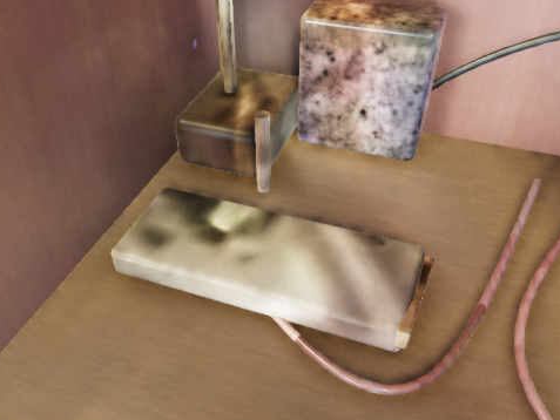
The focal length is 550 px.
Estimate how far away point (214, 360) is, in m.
0.22
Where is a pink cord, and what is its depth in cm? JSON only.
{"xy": [338, 370], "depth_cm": 20.6}
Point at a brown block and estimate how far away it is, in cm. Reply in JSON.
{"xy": [220, 133], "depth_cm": 28.4}
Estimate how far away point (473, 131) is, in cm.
31.6
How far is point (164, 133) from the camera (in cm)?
30.5
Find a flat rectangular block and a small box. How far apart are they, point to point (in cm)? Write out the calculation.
Flat rectangular block: pixel (326, 272), depth ≈ 22.8 cm
Small box: pixel (362, 112), depth ≈ 29.3 cm
Gap across the image ≈ 8.9 cm
Depth gap = 29.3 - 22.8 = 6.5 cm
Total distance = sqrt(gap across the image^2 + depth gap^2) = sqrt(8.9^2 + 6.5^2) = 11.0 cm
